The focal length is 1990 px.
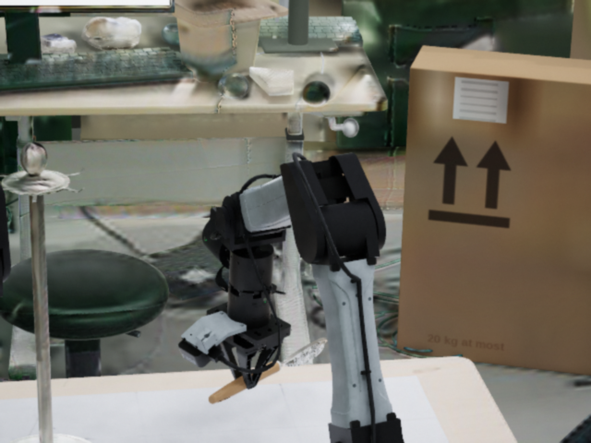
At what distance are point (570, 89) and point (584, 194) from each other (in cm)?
22.6

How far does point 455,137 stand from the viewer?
4.107m

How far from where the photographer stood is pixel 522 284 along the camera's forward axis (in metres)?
4.196

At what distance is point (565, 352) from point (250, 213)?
1865mm

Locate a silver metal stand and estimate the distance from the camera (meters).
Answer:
(31,180), 2.406 meters

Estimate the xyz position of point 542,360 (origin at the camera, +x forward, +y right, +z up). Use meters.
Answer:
(4.250, 0.528, -0.297)

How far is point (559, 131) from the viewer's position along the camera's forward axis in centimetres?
405.4

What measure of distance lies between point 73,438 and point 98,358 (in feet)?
3.426

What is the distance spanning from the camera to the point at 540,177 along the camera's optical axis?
161.39 inches

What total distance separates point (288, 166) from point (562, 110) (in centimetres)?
180.0

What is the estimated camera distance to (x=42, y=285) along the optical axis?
2.468 meters

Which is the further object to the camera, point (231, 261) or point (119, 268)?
point (119, 268)

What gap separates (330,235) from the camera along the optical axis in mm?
2247

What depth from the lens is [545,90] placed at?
4.029 m

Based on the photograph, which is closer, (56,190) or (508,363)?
(56,190)

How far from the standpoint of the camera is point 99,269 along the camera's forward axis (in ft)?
11.935

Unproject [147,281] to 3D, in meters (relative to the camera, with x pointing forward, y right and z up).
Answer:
(3.603, -0.268, -0.108)
